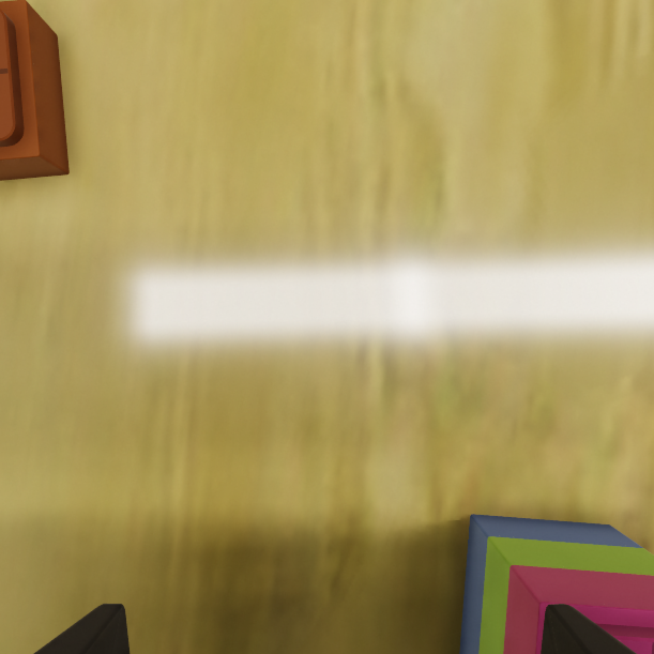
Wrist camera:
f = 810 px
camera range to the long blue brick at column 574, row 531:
7 in
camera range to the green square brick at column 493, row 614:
6 in
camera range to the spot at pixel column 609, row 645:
3 in
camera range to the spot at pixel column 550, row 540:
6 in
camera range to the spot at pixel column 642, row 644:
5 in
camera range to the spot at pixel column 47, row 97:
7 in
